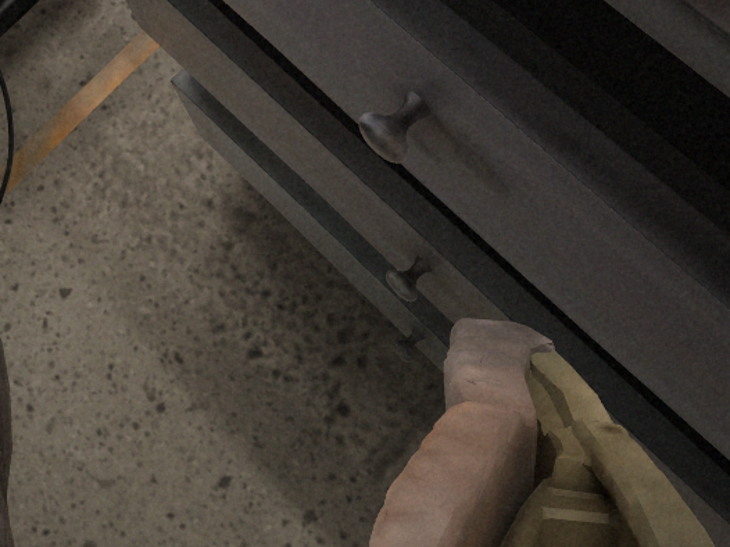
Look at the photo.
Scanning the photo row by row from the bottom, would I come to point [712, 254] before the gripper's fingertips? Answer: No.
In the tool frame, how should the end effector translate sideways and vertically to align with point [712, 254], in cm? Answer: Right 14.1 cm, down 3.3 cm.
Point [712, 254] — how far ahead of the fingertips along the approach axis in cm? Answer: Roughly 14.6 cm.
